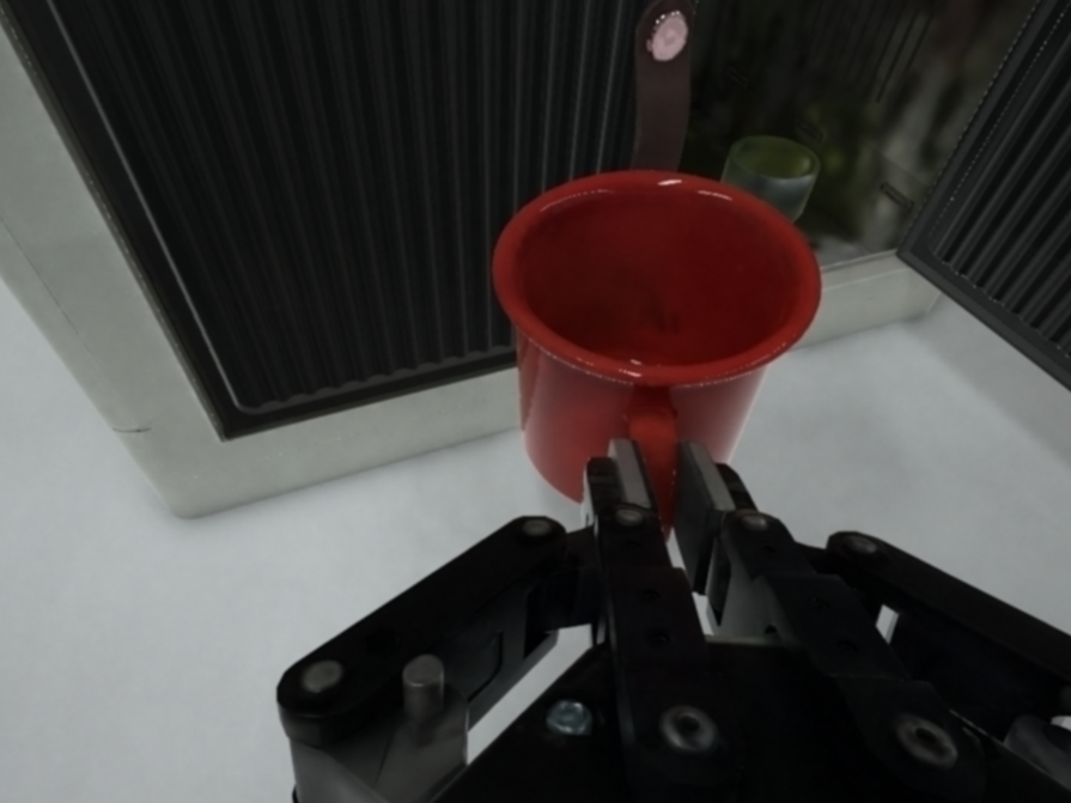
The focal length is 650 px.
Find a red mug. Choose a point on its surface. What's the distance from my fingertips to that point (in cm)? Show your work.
Where the fingertips would meet: at (648, 477), depth ≈ 17.0 cm
Red mug: at (669, 303), depth ≈ 24.1 cm
Ahead = object depth − fingertip depth = 24.1 − 17.0 = 7.1 cm
Right of the fingertips ≈ 2.1 cm
Down from the fingertips ≈ -6.1 cm
Total distance = √(ahead² + right² + down²) = √(7.1² + 2.1² + (-6.1)²) = 9.6 cm
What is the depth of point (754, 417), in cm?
36.2
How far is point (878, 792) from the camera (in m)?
0.069
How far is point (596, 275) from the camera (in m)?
0.233
